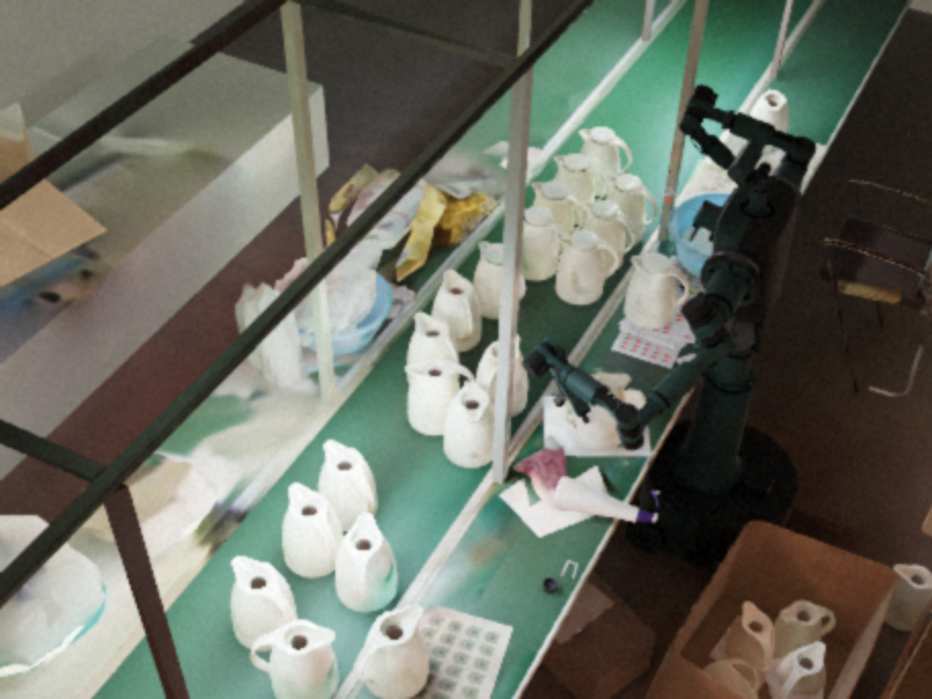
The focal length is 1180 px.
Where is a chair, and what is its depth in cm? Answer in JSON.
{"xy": [898, 270], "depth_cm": 432.6}
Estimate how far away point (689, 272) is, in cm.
385.2
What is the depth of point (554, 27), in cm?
236.7
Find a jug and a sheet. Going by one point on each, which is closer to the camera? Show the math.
Jug: pixel (796, 675), depth ≈ 343.6 cm
Sheet: pixel (542, 518), depth ≈ 311.9 cm
Depths: 311.9 < 343.6
Closer: sheet
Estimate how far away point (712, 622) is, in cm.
377.3
